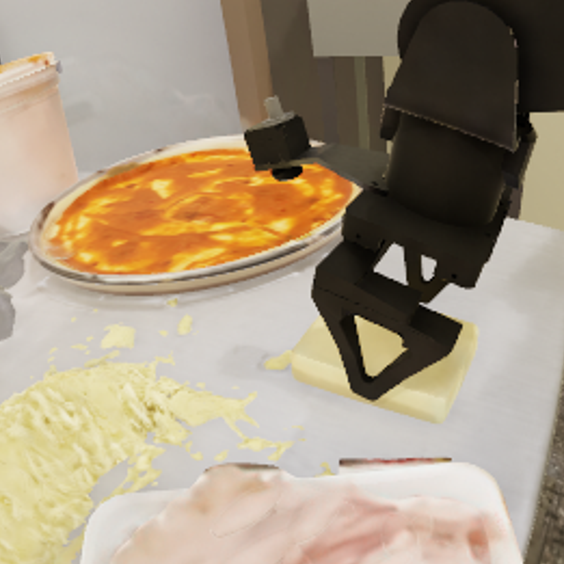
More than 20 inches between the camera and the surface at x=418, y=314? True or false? false
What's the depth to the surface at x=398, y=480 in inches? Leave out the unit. 9.2
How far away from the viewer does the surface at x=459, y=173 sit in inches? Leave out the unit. 9.0
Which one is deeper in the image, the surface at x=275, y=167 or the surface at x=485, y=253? surface at x=275, y=167
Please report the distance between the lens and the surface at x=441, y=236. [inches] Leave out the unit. 9.2
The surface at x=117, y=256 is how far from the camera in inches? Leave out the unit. 19.1
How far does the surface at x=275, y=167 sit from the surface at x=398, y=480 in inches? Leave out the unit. 6.7
